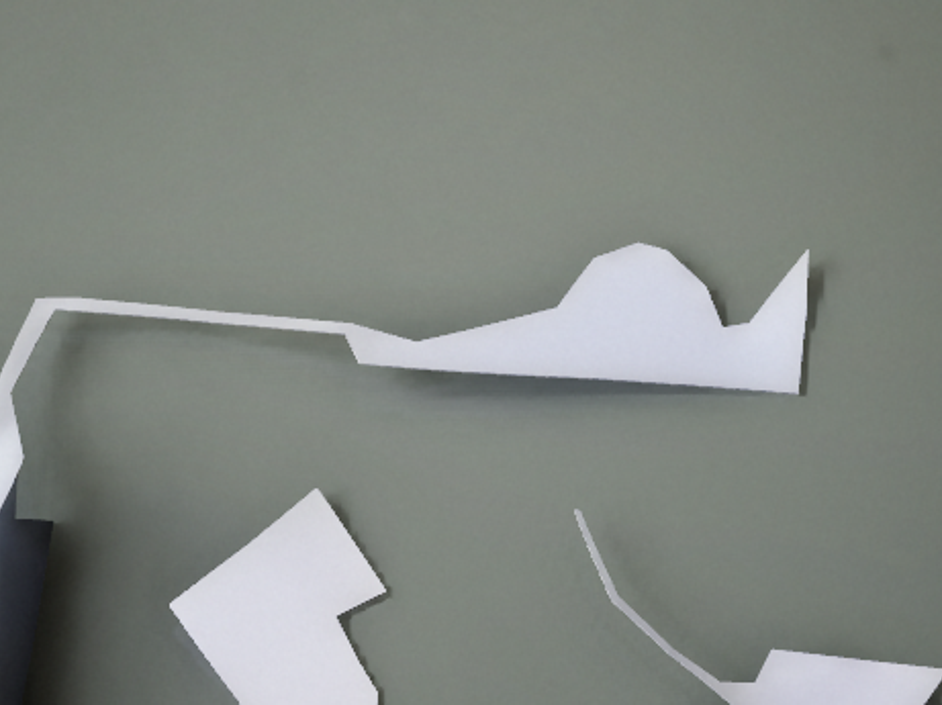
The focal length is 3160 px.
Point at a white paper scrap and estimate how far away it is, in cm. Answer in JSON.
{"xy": [636, 301], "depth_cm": 36.9}
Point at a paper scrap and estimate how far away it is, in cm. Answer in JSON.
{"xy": [785, 689], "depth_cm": 34.3}
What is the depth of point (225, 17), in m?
0.393
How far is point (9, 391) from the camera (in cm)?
35.8
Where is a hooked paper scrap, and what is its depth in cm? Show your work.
Location: (270, 654)
Endpoints: (224, 683), (375, 575)
Size in the image = sqrt((375 - 224)^2 + (683 - 575)^2) = 186 px
Physical size: about 2.1 cm
Distance from the camera = focal length * physical size / size in the image = 3160 * 2.1 / 186 = 35.7 cm
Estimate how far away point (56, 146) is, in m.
0.383
